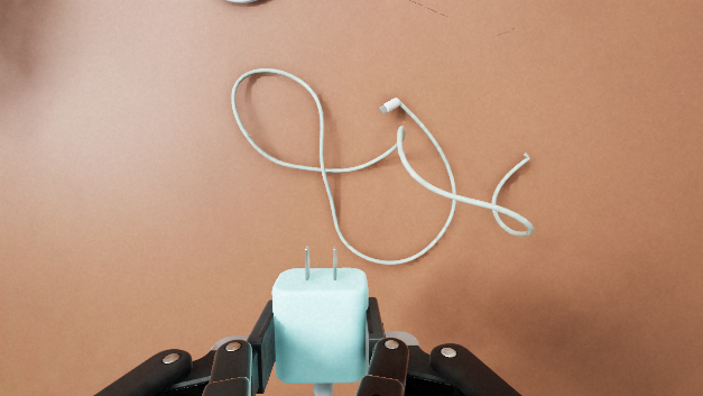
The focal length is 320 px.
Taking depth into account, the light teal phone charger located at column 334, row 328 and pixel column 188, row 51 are 26.3 centimetres apart.
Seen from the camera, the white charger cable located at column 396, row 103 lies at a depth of 27.2 centimetres.
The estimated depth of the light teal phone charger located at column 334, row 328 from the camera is 13.6 centimetres.
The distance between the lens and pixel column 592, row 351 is 33.4 centimetres.
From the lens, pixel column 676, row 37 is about 28.4 centimetres away.
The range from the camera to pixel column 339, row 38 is 27.6 centimetres.
